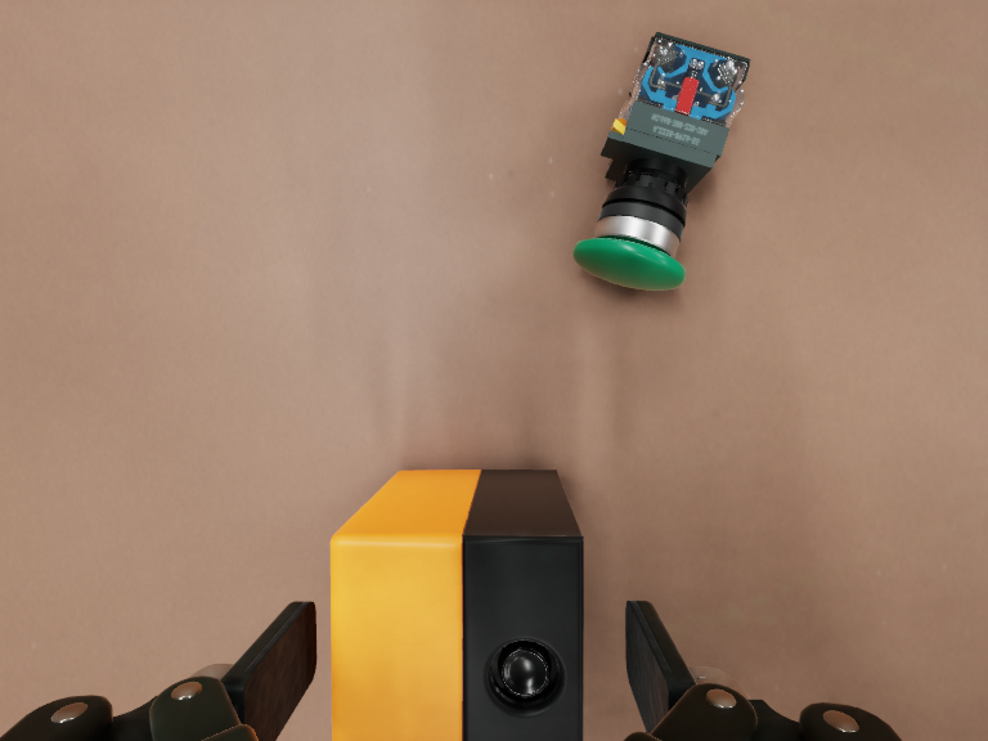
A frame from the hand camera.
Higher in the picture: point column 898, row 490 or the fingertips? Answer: Point column 898, row 490.
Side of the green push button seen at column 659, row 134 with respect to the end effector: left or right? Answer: Right.
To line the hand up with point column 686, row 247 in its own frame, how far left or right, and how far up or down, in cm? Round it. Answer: 8 cm to the right and 12 cm up.
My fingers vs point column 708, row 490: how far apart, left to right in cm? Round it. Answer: 9 cm to the right.
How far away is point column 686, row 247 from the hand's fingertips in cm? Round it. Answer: Roughly 15 cm.
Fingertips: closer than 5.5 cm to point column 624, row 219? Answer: No.
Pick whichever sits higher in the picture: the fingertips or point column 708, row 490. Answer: Point column 708, row 490.
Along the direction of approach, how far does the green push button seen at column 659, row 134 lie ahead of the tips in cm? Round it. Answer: Roughly 2 cm.
